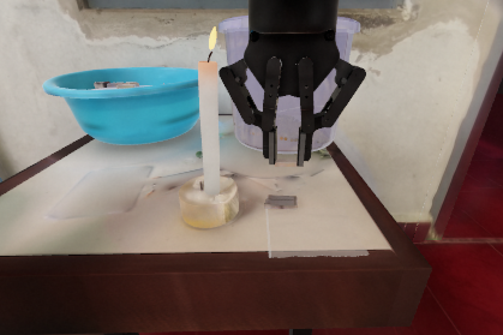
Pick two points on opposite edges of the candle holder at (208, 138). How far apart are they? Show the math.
Real size ≈ 13.9 cm
Edge pixels: (208, 57), (208, 228)
Size in pixels = 228 - 57 = 171 px
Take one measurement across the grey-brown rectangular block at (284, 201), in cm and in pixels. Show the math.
Real size ≈ 3.2 cm
Edge pixels: (265, 201), (297, 201)
Size in pixels = 297 - 265 = 32 px
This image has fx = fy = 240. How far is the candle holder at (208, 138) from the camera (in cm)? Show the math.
Distance = focal length × real size / size in pixels = 240 × 13.9 / 171 = 19.5 cm
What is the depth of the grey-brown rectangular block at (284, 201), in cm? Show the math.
Distance = focal length × real size / size in pixels = 240 × 3.2 / 32 = 24.0 cm
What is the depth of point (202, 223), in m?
0.211
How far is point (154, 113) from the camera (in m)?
0.353
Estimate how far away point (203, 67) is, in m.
0.178
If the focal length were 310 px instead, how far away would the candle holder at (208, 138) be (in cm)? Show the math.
Distance = focal length × real size / size in pixels = 310 × 13.9 / 171 = 25.2 cm
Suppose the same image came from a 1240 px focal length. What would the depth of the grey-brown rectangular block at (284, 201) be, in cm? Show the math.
Distance = focal length × real size / size in pixels = 1240 × 3.2 / 32 = 124.0 cm
